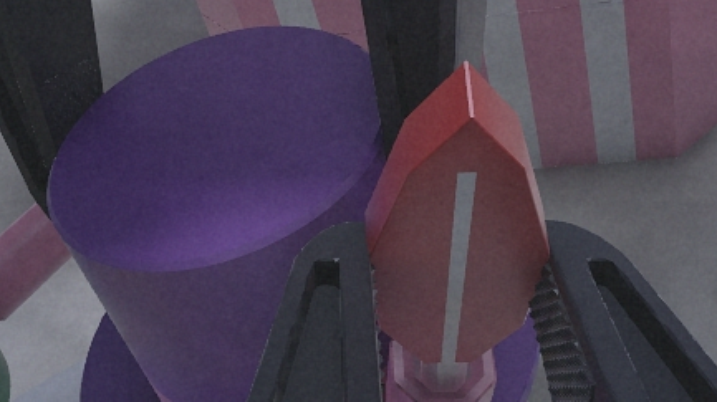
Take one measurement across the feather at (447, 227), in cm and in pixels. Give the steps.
Real size ~ 1.7 cm
Edges: (366, 239), (544, 214)
Apparent size = sqrt((544 - 366)**2 + (239 - 214)**2) = 180 px
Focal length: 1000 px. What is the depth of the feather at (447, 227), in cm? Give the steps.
Distance from the camera = focal length * real size / apparent size = 1000 * 1.7 / 180 = 9.4 cm
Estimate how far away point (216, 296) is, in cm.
12.1
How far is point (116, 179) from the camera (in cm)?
13.4
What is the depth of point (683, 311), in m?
0.324
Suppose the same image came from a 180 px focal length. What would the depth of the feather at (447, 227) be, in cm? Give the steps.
Distance from the camera = focal length * real size / apparent size = 180 * 1.7 / 180 = 1.7 cm
